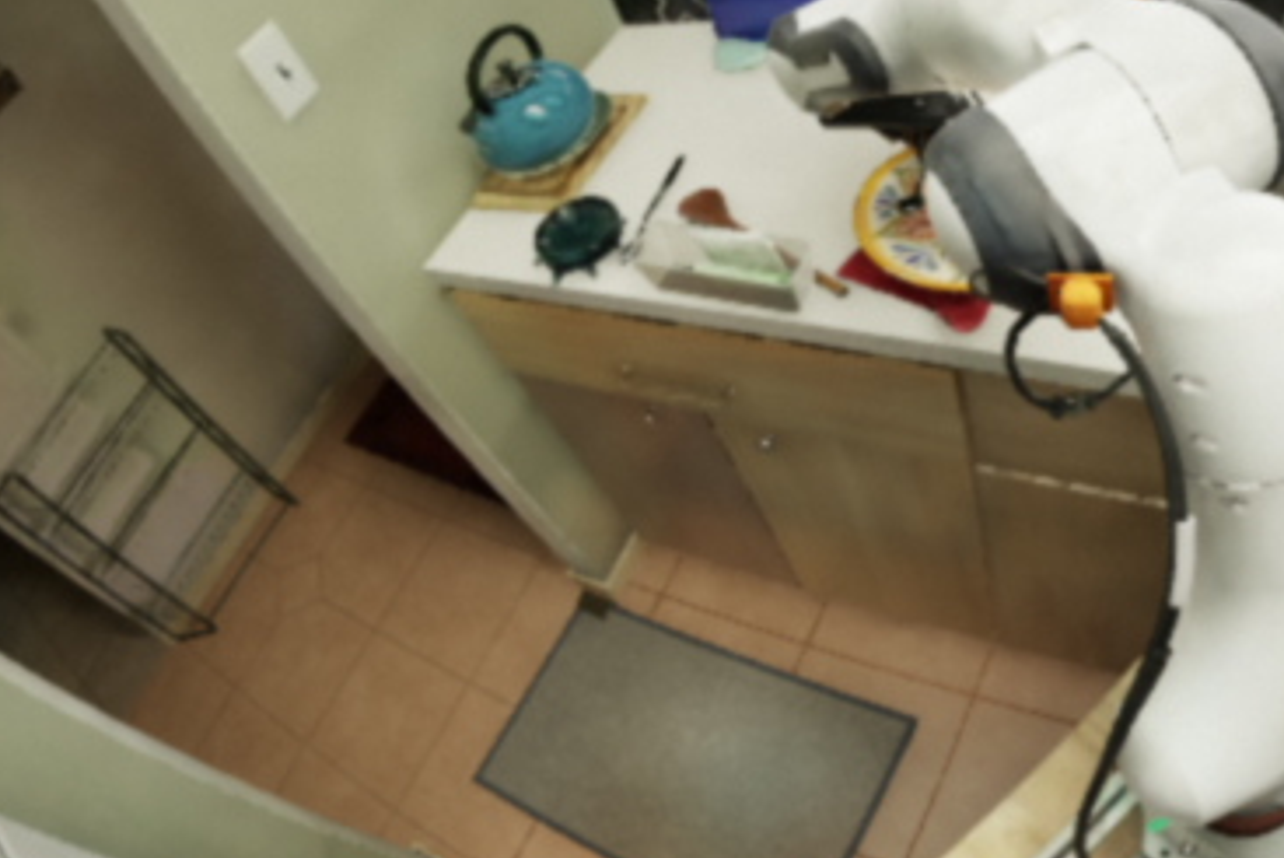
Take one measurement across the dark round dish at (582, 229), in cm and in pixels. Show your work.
True size ≈ 12.9 cm
Edge pixels: (547, 269), (613, 203)
Apparent size = √((613 − 547)² + (269 − 203)²) = 93 px
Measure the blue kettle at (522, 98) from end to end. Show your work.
True size ≈ 18.7 cm
Edge pixels: (472, 149), (559, 63)
Apparent size = √((559 − 472)² + (149 − 63)²) = 122 px
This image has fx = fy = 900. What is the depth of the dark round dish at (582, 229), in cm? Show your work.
Depth = focal length × true size / apparent size = 900 × 12.9 / 93 = 124.8 cm
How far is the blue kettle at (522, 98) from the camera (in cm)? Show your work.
Depth = focal length × true size / apparent size = 900 × 18.7 / 122 = 138.0 cm
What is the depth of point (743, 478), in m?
1.431
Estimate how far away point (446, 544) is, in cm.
219.8
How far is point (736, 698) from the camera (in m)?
1.671
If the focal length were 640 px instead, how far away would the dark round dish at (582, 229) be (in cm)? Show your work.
Depth = focal length × true size / apparent size = 640 × 12.9 / 93 = 88.8 cm
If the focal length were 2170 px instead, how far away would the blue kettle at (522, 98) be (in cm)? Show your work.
Depth = focal length × true size / apparent size = 2170 × 18.7 / 122 = 332.6 cm
